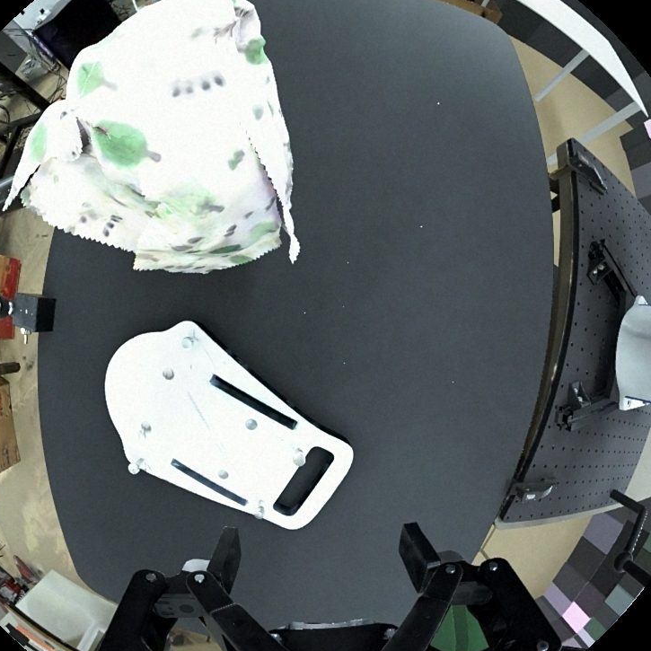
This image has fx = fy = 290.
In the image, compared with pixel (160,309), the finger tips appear lower.
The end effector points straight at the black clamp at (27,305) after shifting 0.366m left and 0.147m up.
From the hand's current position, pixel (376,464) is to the right.
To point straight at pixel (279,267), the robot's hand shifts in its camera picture up.
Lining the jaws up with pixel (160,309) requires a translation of 0.167m left and 0.141m up.
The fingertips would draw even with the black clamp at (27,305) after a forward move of 0.112m.
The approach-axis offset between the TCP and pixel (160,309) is 0.150m.
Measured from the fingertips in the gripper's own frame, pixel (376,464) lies 0.071m right, 0.032m down and 0.163m forward.
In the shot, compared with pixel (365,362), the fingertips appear lower.
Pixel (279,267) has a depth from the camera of 0.292m.
